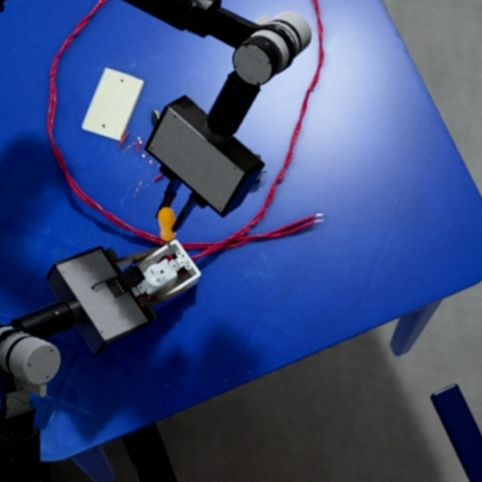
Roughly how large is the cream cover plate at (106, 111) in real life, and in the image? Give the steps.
True span ≈ 11.2 cm
Opposite edges: (100, 135), (124, 74)
Span in the image = √((124 - 100)² + (135 - 74)²) = 66 px
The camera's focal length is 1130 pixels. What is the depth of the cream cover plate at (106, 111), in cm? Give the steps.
Depth = focal length × true span / span in the image = 1130 × 11.2 / 66 = 191.8 cm
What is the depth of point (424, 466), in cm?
245.8
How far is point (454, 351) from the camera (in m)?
2.548
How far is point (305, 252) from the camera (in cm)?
179.3
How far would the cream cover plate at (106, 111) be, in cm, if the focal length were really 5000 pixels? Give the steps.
Depth = focal length × true span / span in the image = 5000 × 11.2 / 66 = 848.5 cm
